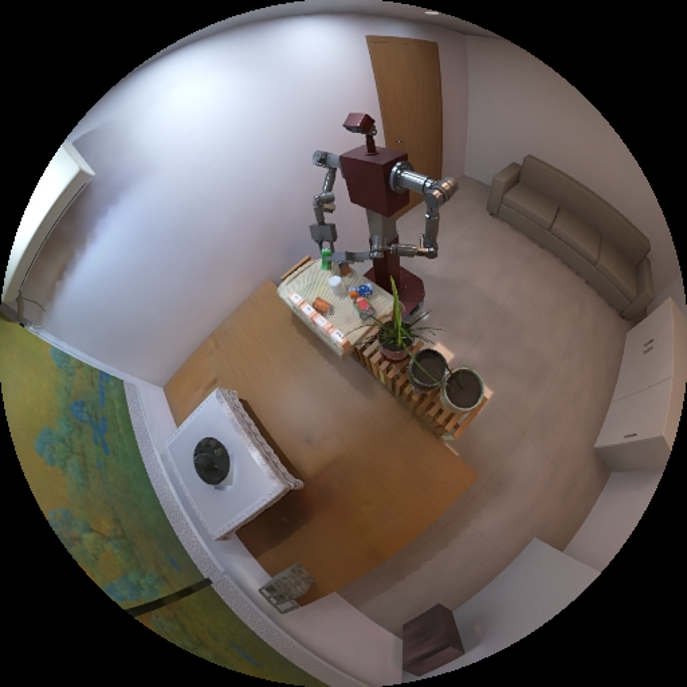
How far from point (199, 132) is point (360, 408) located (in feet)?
6.18

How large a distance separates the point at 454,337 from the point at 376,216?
121.6 cm

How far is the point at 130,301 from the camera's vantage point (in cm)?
111.7

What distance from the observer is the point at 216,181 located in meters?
1.08

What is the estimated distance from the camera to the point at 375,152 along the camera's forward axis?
0.80 m

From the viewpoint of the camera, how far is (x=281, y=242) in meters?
1.76

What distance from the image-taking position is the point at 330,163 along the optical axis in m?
1.01

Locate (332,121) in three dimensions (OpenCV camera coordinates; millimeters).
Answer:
(-85, -1648, 1219)

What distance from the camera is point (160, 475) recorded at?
3.252ft

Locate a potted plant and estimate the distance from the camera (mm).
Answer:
(395, 334), 996 mm

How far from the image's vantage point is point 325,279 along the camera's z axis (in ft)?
4.53

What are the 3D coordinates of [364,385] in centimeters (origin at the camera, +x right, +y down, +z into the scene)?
(12.3, 24.9, 138.6)

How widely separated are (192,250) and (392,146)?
199.0cm

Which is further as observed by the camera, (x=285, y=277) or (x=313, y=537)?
(x=285, y=277)

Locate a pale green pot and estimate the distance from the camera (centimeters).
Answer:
[463, 383], 88.2 centimeters

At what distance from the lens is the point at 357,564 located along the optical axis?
0.94m

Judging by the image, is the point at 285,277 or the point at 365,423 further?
the point at 285,277

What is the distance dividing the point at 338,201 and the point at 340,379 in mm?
1528
